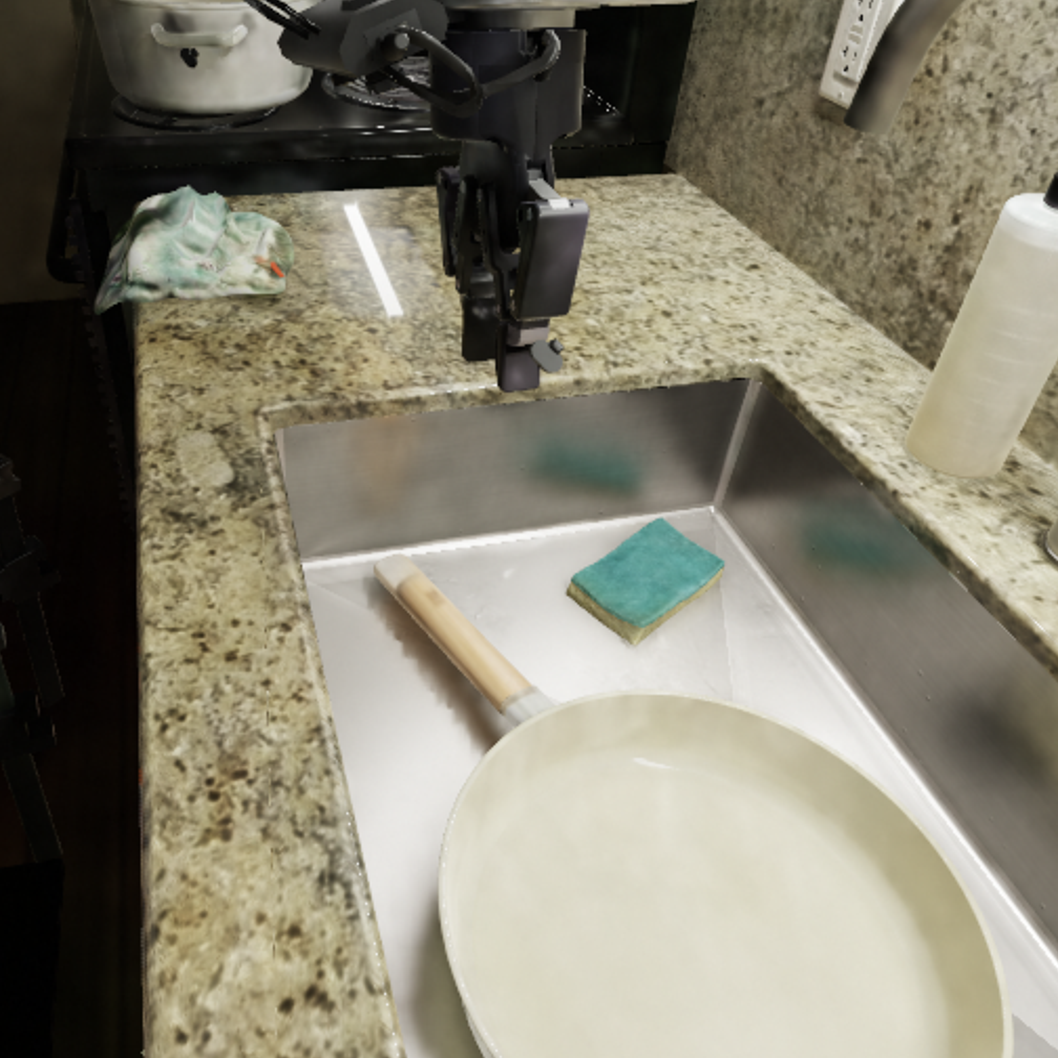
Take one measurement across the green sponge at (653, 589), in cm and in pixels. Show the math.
Actual span ≈ 7.2 cm
Endpoints: (619, 544), (673, 615)
Span in the image = √((673 − 619)² + (615 − 544)²) = 89 px
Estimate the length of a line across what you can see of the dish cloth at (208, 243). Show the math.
Actual span ≈ 16.3 cm
Endpoints: (109, 254), (289, 235)
Span in the image = √((289 − 109)² + (254 − 235)²) = 181 px
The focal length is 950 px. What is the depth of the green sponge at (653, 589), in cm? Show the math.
Depth = focal length × actual span ÷ span in the image = 950 × 7.2 ÷ 89 = 76.9 cm
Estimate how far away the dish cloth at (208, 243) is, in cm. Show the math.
Depth = focal length × actual span ÷ span in the image = 950 × 16.3 ÷ 181 = 85.6 cm
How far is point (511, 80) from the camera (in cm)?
38.6
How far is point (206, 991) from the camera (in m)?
0.354
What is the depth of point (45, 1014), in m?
1.033
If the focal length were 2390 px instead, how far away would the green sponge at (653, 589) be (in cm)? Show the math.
Depth = focal length × actual span ÷ span in the image = 2390 × 7.2 ÷ 89 = 193.3 cm
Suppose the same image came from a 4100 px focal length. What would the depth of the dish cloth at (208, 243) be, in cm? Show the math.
Depth = focal length × actual span ÷ span in the image = 4100 × 16.3 ÷ 181 = 369.2 cm
